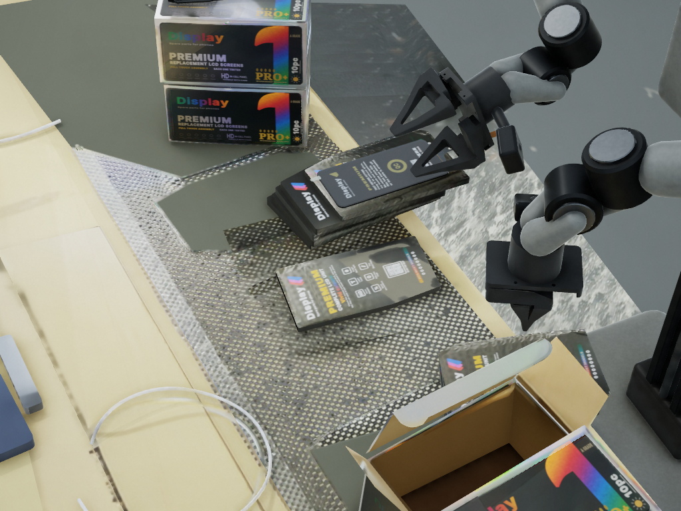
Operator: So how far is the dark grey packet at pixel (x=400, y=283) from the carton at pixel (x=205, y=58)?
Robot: approx. 1.3 ft
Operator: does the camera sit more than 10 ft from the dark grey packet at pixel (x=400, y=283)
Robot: no
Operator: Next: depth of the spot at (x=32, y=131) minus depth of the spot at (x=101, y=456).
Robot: approx. 1.1 ft
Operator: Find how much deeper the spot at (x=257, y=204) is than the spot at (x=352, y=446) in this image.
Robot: approx. 0.8 ft
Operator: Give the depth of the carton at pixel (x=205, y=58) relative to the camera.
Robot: approx. 5.2 ft
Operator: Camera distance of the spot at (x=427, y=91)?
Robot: approx. 4.8 ft
